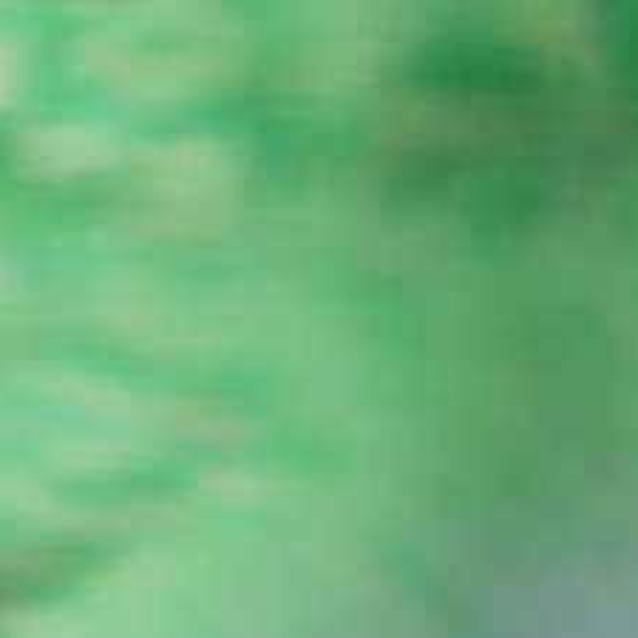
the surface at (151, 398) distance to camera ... 9.1 centimetres
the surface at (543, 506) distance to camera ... 9.5 centimetres
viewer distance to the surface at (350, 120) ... 8.3 centimetres
